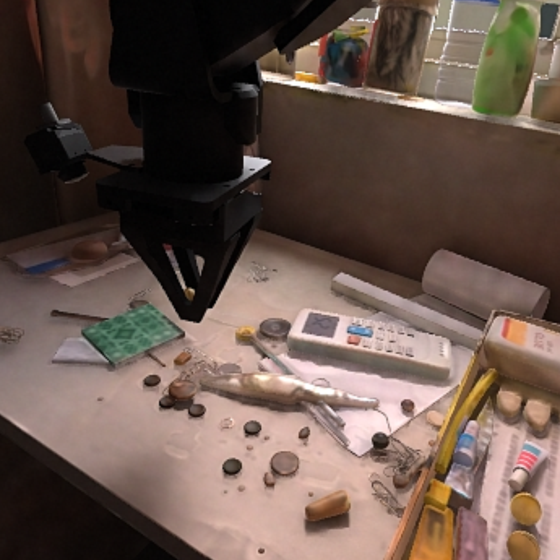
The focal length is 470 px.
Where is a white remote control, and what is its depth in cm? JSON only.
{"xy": [338, 344], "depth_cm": 41.9}
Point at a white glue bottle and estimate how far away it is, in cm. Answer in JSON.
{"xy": [542, 367], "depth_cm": 39.2}
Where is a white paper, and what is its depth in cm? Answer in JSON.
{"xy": [357, 430], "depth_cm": 35.0}
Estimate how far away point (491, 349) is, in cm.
40.5
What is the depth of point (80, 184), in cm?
63.8
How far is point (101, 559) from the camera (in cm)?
83.9
